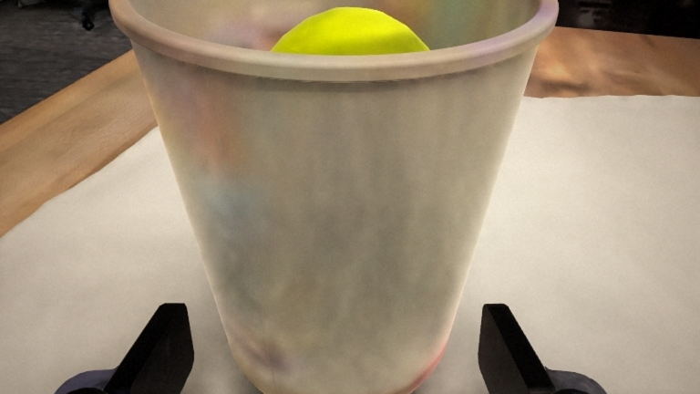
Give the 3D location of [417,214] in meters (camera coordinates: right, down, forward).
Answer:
(0.014, 0.004, 0.101)

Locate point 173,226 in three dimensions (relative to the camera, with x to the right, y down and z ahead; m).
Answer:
(-0.080, 0.014, 0.223)

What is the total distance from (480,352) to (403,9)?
0.353 ft

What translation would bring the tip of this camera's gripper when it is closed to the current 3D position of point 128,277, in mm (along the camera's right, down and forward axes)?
(-85, -2, 42)

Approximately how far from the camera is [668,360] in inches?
6.53

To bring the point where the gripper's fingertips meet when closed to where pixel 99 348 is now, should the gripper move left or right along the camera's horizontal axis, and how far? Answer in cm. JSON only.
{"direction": "left", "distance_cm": 8.3}

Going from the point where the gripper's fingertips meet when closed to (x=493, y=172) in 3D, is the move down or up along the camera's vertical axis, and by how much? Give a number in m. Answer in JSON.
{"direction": "up", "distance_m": 0.040}

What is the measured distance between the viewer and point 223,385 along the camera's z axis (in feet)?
0.527

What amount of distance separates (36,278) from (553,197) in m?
0.234

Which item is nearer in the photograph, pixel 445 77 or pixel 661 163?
pixel 445 77

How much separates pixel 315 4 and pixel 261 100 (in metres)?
0.089

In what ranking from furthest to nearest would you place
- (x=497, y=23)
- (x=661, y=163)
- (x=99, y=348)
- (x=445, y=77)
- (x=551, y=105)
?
1. (x=551, y=105)
2. (x=661, y=163)
3. (x=99, y=348)
4. (x=497, y=23)
5. (x=445, y=77)

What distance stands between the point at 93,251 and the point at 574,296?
198 mm

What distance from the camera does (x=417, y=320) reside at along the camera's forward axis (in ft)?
0.422

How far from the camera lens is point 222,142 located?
0.091m

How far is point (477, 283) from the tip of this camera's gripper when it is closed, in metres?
0.070

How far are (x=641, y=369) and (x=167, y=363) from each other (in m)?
0.150

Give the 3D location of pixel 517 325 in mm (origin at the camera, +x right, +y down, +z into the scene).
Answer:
(44, 34, 128)

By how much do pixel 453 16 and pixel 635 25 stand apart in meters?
1.164

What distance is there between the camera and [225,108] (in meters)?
0.085

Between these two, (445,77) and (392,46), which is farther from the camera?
(392,46)

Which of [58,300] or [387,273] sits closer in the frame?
[387,273]

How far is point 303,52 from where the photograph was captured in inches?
4.68

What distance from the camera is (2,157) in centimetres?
29.0

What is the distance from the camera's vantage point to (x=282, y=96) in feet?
0.263

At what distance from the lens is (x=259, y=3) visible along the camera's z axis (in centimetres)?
15.1

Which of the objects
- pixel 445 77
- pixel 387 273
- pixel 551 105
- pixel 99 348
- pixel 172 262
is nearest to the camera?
pixel 445 77
